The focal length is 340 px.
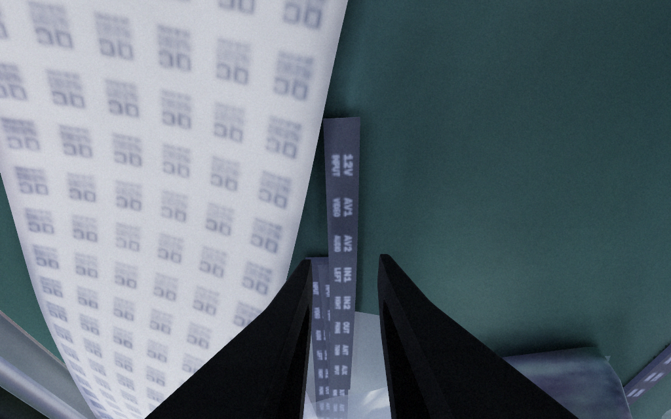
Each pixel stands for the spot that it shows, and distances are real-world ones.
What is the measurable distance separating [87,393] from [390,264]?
218 millimetres

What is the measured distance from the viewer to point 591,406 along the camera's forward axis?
0.477 ft

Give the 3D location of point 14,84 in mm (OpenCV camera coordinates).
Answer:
(-101, -39, 106)

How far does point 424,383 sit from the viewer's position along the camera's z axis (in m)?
0.061

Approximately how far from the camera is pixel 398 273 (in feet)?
0.312

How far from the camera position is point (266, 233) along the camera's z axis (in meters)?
0.117

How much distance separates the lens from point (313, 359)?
19.2cm

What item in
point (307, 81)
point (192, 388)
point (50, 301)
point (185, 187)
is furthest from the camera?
point (50, 301)

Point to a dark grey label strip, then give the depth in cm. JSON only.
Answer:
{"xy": [338, 213], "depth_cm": 13.0}

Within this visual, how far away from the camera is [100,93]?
108 mm

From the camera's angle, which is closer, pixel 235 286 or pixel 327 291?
pixel 235 286

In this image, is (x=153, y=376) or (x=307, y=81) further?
(x=153, y=376)

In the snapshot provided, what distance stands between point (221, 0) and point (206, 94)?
27 mm

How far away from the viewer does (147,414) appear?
0.183m

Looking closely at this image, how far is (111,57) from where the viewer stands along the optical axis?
0.101 m

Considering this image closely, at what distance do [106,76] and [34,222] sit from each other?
70 millimetres

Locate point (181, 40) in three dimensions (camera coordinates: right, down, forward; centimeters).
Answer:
(-4.4, -4.9, 9.7)

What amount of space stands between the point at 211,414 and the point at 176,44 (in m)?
0.096
